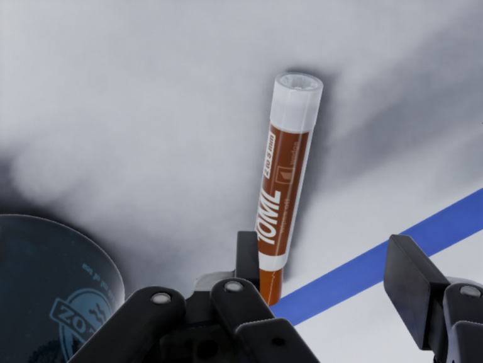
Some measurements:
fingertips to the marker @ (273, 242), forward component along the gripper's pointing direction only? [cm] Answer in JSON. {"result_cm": 3.5}
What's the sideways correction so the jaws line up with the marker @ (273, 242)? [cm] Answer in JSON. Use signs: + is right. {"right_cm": -1.5}
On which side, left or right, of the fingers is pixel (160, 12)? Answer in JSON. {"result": "left"}
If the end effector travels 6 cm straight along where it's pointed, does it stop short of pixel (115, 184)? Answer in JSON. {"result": false}
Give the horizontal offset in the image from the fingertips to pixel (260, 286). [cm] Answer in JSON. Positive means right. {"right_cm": -2.0}
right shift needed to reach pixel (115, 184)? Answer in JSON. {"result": false}
